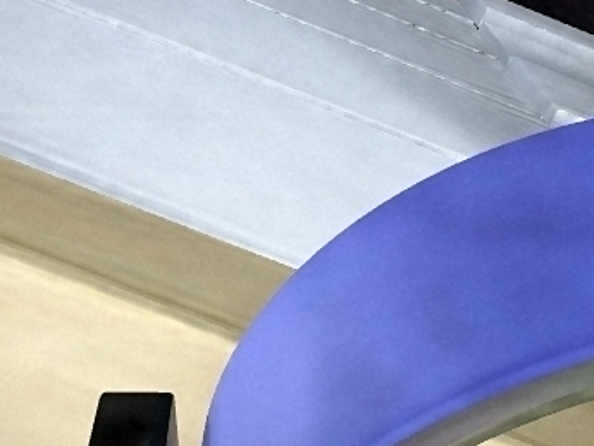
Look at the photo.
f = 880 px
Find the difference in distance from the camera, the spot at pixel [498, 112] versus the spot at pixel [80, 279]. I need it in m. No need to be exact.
0.29
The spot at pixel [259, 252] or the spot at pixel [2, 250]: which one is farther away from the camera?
spot at pixel [259, 252]
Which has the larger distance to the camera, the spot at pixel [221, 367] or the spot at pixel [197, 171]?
spot at pixel [197, 171]
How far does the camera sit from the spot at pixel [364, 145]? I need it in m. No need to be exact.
0.31
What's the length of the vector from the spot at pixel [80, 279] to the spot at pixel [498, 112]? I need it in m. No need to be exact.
0.33
